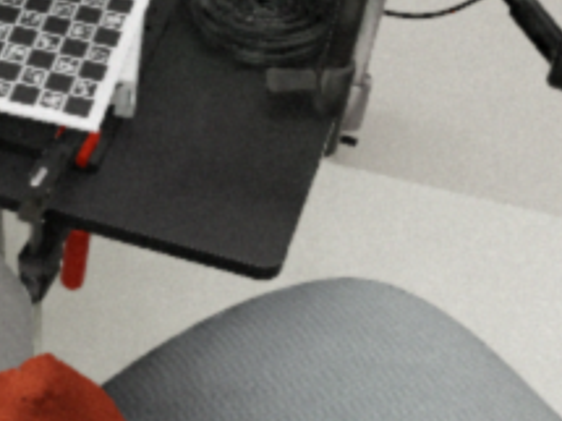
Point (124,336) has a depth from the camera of 1.92 metres.
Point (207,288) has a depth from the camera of 1.99 metres.
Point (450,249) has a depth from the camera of 2.09 metres.
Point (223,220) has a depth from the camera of 1.06 metres.
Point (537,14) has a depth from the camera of 0.96 metres.
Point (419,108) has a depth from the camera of 2.28 metres.
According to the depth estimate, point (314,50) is 1.19 metres from the camera.
